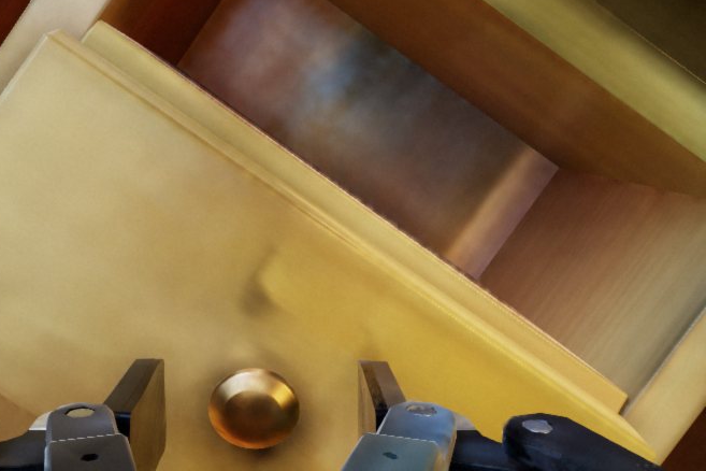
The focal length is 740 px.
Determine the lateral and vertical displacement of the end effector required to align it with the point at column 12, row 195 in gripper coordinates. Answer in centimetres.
left: 6.5 cm, then up: 4.8 cm
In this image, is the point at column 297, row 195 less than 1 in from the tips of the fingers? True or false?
false
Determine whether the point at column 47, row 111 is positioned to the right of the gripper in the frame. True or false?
false
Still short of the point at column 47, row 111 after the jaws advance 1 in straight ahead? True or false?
false
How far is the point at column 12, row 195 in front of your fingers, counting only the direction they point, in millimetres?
15 mm
